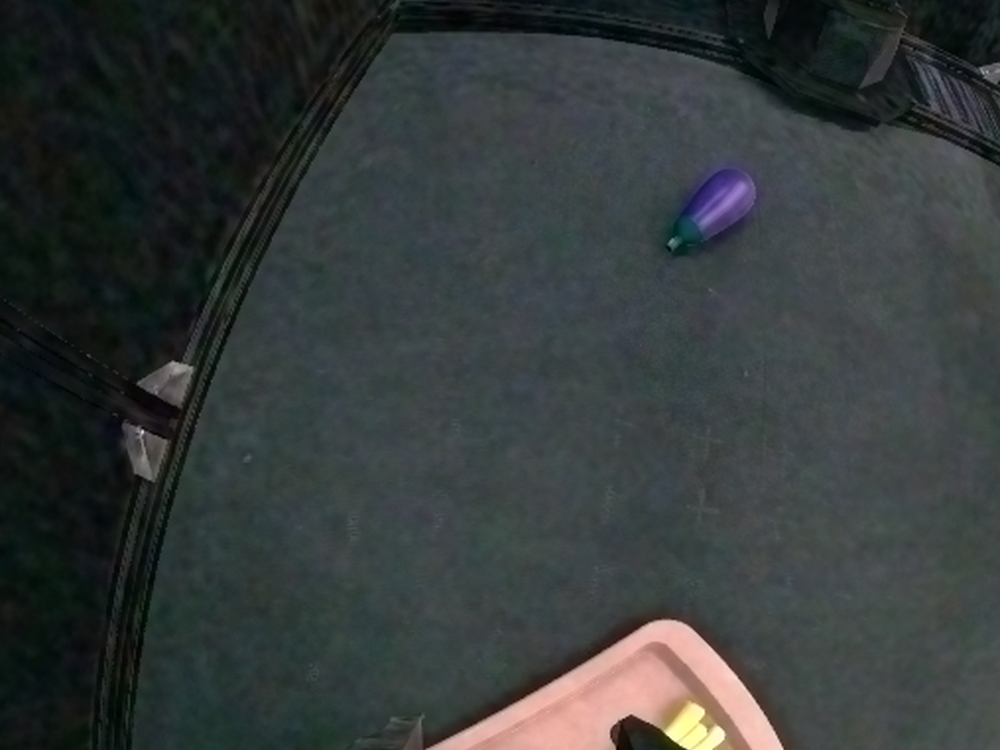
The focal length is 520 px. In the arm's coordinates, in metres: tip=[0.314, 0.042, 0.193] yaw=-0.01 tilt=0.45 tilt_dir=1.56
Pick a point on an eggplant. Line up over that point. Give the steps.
Eggplant: pixel (709, 203)
Where the gripper would land: (523, 652)
Error right in the image ≈ 0.115 m
Error up in the image ≈ 0.256 m
Image right, in the arm's axes = (cos(yaw), sin(yaw)) = (cos(-0.01), sin(-0.01)) = (1.000, -0.010)
Image up, in the arm's axes = (-sin(yaw), cos(yaw)) = (0.010, 1.000)
Move = error right × image right + error up × image up = 0.115 × (1.000, -0.010) + 0.256 × (0.010, 1.000) = (0.118, 0.255) m
Goal = tip + move = (0.314, 0.042) + (0.118, 0.255) = (0.432, 0.297) m
Length of the move = √(0.118² + 0.255²) = 0.281 m
Already lined up (within 0.02 m)? 0.281 ≥ 0.02, so no
